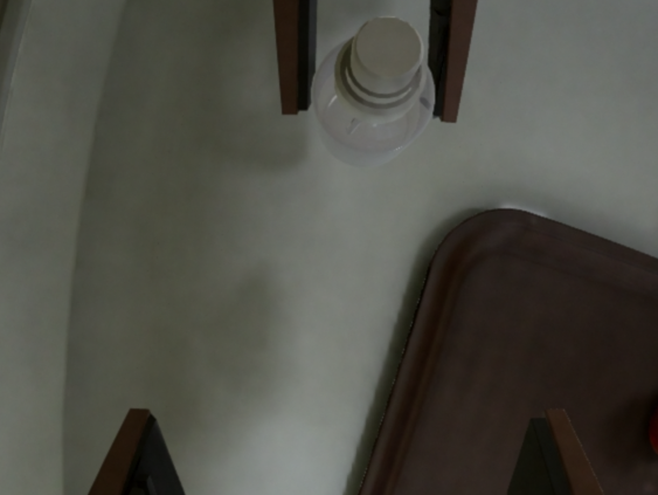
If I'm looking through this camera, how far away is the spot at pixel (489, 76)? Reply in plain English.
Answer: The range from the camera to the spot at pixel (489, 76) is 312 mm.
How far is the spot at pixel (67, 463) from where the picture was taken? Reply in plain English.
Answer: The camera sees the spot at pixel (67, 463) at a depth of 341 mm.
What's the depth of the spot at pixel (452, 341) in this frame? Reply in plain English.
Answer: The range from the camera to the spot at pixel (452, 341) is 320 mm.
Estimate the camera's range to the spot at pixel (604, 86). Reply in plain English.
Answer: Along the camera's viewing axis, the spot at pixel (604, 86) is 308 mm out.
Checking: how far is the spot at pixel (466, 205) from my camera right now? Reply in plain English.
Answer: Seen from the camera, the spot at pixel (466, 205) lies at a depth of 318 mm.
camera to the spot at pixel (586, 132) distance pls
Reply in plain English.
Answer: The spot at pixel (586, 132) lies at roughly 311 mm from the camera.
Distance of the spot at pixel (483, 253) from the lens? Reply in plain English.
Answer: The spot at pixel (483, 253) has a depth from the camera of 315 mm.
